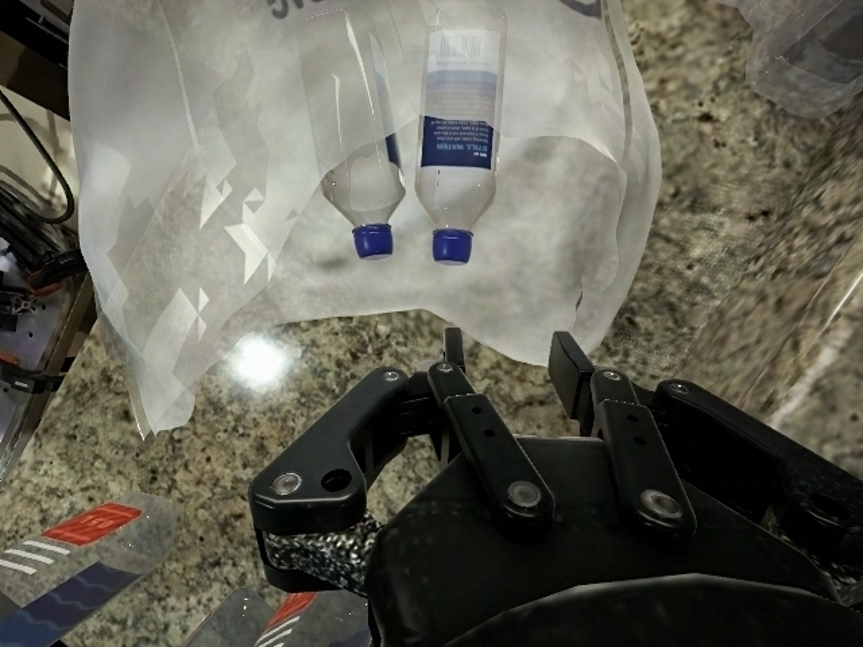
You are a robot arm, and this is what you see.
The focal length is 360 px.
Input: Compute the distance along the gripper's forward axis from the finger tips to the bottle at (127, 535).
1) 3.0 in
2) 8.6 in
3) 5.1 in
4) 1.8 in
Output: 4
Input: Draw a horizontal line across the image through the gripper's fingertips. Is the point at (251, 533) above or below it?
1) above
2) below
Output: 2
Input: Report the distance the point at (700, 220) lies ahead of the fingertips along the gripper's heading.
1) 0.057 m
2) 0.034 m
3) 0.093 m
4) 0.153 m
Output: 4
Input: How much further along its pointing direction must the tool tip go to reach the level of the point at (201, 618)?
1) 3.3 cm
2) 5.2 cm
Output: 2
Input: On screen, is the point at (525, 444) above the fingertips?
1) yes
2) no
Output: 2
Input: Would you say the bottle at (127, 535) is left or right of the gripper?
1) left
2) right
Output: 1
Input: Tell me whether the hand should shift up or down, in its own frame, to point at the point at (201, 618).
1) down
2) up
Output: 1
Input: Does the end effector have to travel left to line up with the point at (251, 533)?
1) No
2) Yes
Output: 2
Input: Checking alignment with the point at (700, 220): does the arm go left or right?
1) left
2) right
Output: 2
